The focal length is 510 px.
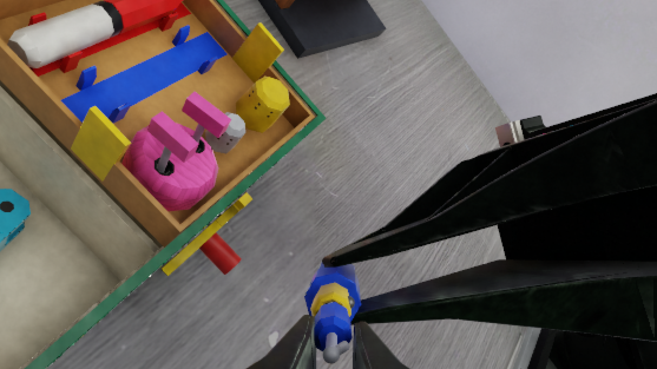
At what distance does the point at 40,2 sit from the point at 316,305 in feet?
0.76

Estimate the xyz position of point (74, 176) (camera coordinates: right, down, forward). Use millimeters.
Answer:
(-126, -4, 255)

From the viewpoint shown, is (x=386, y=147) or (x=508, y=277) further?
(x=386, y=147)

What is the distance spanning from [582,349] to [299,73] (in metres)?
0.38

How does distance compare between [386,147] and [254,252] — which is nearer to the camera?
[254,252]

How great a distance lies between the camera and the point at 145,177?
0.25 m

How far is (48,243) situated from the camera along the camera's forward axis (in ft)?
0.92

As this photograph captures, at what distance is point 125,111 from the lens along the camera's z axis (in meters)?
0.27

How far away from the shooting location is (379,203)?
1.537 ft

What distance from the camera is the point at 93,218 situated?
0.881 ft

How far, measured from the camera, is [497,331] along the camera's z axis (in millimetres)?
489

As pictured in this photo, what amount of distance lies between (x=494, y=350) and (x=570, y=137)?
36.6cm

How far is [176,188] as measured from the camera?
0.25 metres

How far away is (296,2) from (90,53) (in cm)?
26.8

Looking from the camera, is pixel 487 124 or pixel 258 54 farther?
pixel 487 124

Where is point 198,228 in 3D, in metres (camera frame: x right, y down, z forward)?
(-0.063, 0.022, 0.247)

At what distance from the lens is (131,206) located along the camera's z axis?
9.88 inches

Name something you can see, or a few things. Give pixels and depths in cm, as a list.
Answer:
- red tapered cylinder (155, 7): 30.1 cm
- blue faceted cylinder (330, 329): 11.8 cm
- yellow faceted cylinder (257, 101): 30.8 cm
- white cap (65, 37): 25.6 cm
